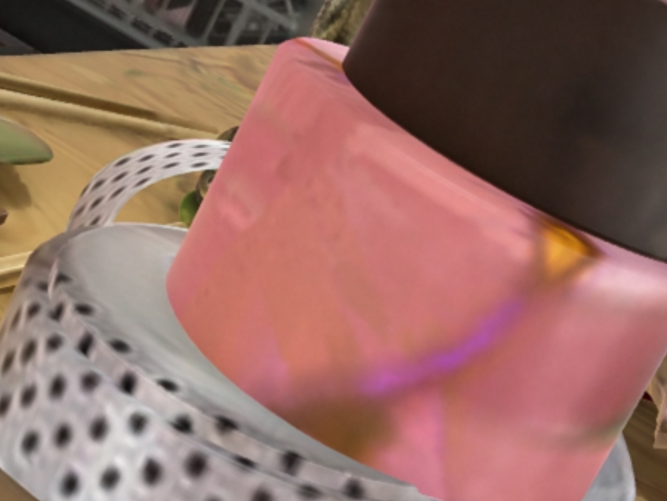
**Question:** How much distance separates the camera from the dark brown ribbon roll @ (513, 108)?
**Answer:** About 19.8 cm from the camera.

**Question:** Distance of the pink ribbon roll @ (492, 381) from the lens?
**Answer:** 19.8 cm or so.

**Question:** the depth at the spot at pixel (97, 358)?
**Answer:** Approximately 19.9 cm.

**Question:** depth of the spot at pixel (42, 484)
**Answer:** It's roughly 20.1 cm from the lens.

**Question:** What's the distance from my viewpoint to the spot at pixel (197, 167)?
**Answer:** 23.9 cm or so.

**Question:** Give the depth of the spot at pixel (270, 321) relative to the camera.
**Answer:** Approximately 20.2 cm.

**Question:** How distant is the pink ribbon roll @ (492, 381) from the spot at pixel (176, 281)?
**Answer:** Somewhere around 4.8 cm.

